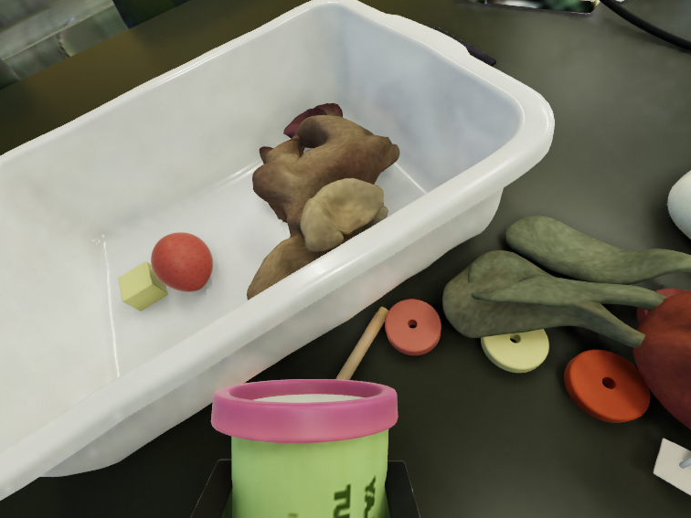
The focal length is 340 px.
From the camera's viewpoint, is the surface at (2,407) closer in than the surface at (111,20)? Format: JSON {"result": true}
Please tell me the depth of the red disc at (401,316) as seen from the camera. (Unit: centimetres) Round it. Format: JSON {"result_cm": 23}
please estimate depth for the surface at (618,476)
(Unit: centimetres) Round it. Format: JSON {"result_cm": 18}
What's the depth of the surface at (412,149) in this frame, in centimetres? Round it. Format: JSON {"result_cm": 30}
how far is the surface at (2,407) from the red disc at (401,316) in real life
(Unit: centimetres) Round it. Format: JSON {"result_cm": 24}
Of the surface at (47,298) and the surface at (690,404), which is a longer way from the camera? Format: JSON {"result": "surface at (47,298)"}
